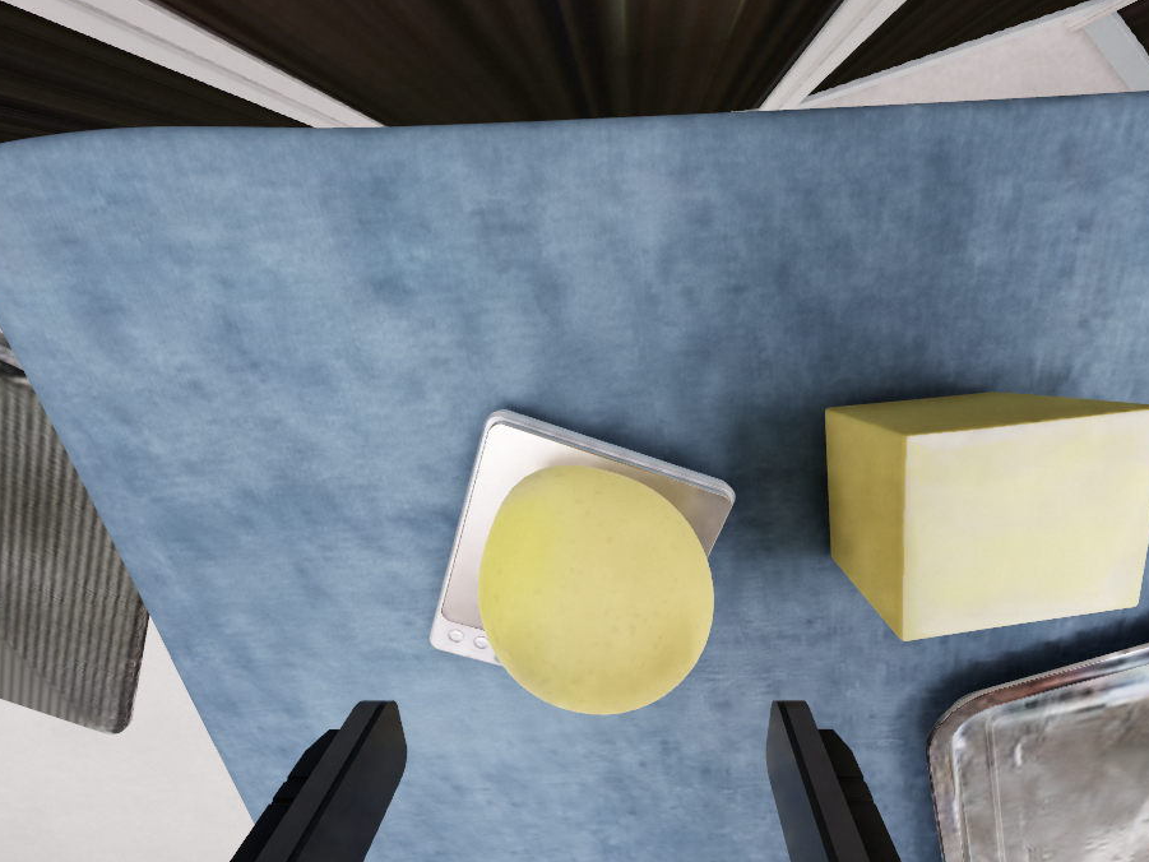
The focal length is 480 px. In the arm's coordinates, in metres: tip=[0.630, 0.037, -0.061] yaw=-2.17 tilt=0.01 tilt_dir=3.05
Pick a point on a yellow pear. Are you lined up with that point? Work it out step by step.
Yellow pear: at (587, 626)
Spot straight below the gripper: (590, 676)
Gap right in the image ≈ -0.001 m
Gap up in the image ≈ 0.012 m
Image right, in the arm's axes = (cos(yaw), sin(yaw)) = (cos(-2.17), sin(-2.17)) = (-0.564, -0.826)
Image up, in the arm's axes = (-sin(yaw), cos(yaw)) = (0.826, -0.564)
Move = gap right * image right + gap up * image up = -0.001 * (-0.564, -0.826) + 0.012 * (0.826, -0.564) = (0.010, -0.006) m
Target = tip + move = (0.630, 0.037) + (0.010, -0.006) = (0.640, 0.031) m
Length of the move = sqrt(0.010^2 + (-0.006)^2) = 0.012 m
Lined up (within 0.02 m)? 0.012 < 0.02, so yes
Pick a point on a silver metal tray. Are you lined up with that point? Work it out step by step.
Silver metal tray: at (1089, 805)
Spot straight below the gripper: (590, 676)
Gap right in the image ≈ 0.277 m
Gap up in the image ≈ -0.195 m
Image right, in the arm's axes = (cos(yaw), sin(yaw)) = (cos(-2.17), sin(-2.17)) = (-0.564, -0.826)
Image up, in the arm's axes = (-sin(yaw), cos(yaw)) = (0.826, -0.564)
Move = gap right * image right + gap up * image up = 0.277 * (-0.564, -0.826) + (-0.195) * (0.826, -0.564) = (-0.317, -0.119) m
Target = tip + move = (0.630, 0.037) + (-0.317, -0.119) = (0.313, -0.082) m
Length of the move = sqrt((-0.317)^2 + (-0.119)^2) = 0.339 m
Lined up (within 0.02 m)? 0.339 >= 0.02, so no
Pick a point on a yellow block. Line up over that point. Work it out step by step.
Yellow block: at (940, 510)
Spot straight below the gripper: (590, 676)
Gap right in the image ≈ 0.101 m
Gap up in the image ≈ 0.034 m
Image right, in the arm's axes = (cos(yaw), sin(yaw)) = (cos(-2.17), sin(-2.17)) = (-0.564, -0.826)
Image up, in the arm's axes = (-sin(yaw), cos(yaw)) = (0.826, -0.564)
Move = gap right * image right + gap up * image up = 0.101 * (-0.564, -0.826) + 0.034 * (0.826, -0.564) = (-0.029, -0.103) m
Target = tip + move = (0.630, 0.037) + (-0.029, -0.103) = (0.601, -0.066) m
Length of the move = sqrt((-0.029)^2 + (-0.103)^2) = 0.107 m
Lined up before the move (within 0.02 m)? 0.107 >= 0.02, so no
